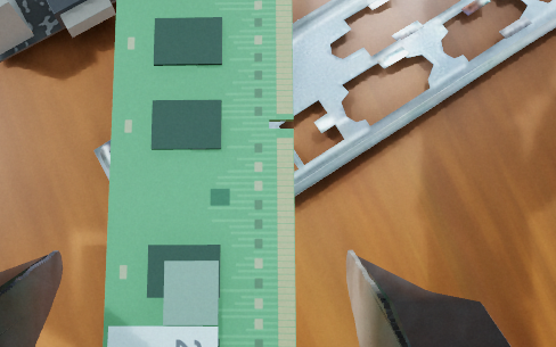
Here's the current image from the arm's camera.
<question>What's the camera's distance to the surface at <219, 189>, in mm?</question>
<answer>117 mm</answer>
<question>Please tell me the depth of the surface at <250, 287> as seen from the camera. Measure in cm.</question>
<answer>11.5 cm</answer>
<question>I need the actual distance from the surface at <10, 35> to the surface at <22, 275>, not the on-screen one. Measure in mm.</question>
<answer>149 mm</answer>
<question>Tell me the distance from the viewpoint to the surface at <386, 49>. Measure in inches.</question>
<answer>9.6 in</answer>
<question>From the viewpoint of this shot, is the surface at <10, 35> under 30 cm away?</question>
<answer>Yep</answer>
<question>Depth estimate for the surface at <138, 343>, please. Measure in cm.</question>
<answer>11.2 cm</answer>
